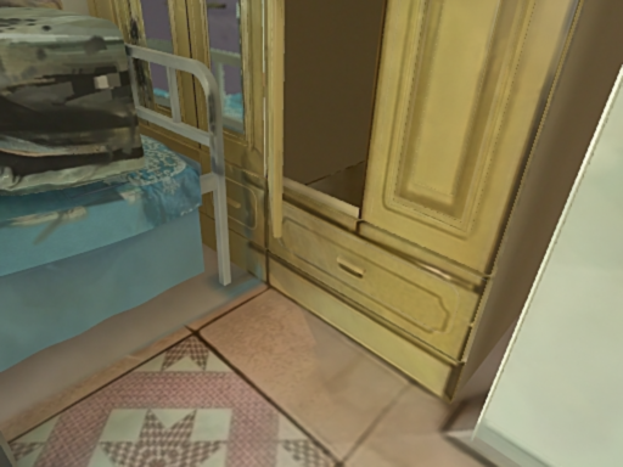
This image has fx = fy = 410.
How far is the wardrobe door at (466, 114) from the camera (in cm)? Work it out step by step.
Actual size: about 29.6 cm
Endpoints: (377, 85), (539, 138)
Size in the image = sqrt((539 - 377)^2 + (138 - 85)^2) = 170 px
Depth = focal length * actual size / size in the image = 410 * 29.6 / 170 = 71.4 cm
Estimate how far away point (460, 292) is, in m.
0.815
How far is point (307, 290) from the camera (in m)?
1.158
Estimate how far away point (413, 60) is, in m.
0.709
